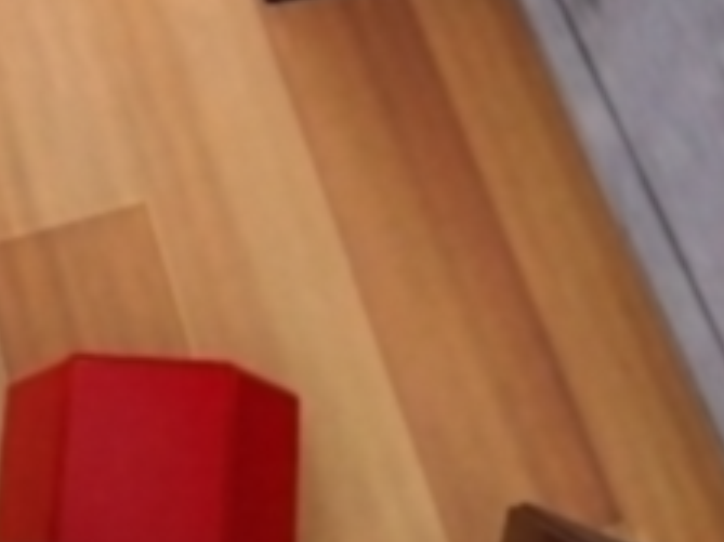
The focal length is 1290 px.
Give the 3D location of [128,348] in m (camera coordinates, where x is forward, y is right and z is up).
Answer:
(0.208, -0.038, -0.013)

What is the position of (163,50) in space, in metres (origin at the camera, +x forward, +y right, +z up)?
(0.224, -0.035, 0.039)

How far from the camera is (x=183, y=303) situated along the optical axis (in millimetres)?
212

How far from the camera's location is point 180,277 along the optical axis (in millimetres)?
213

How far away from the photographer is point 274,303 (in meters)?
0.214

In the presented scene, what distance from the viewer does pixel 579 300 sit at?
8.73 inches

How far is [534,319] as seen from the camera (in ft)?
0.720

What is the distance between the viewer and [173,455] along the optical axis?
6.56 inches

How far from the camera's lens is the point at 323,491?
0.206 meters

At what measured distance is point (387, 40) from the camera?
0.759ft

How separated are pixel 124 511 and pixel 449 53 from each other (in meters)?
0.108

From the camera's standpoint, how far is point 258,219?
218 millimetres

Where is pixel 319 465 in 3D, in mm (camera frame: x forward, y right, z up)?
(207, -7, -30)
